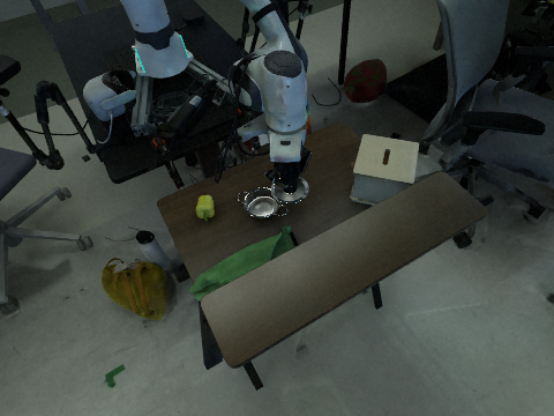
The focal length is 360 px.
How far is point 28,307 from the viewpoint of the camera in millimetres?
1623

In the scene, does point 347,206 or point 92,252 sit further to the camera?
point 92,252

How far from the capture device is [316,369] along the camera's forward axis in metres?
1.378

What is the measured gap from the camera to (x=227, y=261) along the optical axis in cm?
86.6

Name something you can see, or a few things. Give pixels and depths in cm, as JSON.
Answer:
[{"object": "metal pot lid", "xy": [286, 198], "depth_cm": 92.5}]

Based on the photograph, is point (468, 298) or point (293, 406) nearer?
point (293, 406)

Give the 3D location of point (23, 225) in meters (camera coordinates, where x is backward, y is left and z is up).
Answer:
(-1.895, 1.281, -0.091)

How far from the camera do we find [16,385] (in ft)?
4.707

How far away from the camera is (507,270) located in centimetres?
155.1

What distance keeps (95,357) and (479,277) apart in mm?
1635

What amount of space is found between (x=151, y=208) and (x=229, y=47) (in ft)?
3.049

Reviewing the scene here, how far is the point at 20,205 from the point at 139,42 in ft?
4.513

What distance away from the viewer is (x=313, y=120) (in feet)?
7.292

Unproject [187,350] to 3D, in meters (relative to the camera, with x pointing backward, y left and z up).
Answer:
(-1.459, 0.354, -0.568)

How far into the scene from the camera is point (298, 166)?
34.16 inches

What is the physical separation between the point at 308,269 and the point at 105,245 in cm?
139.1

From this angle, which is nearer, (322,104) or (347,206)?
(347,206)

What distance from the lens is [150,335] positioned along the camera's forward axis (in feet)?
4.945
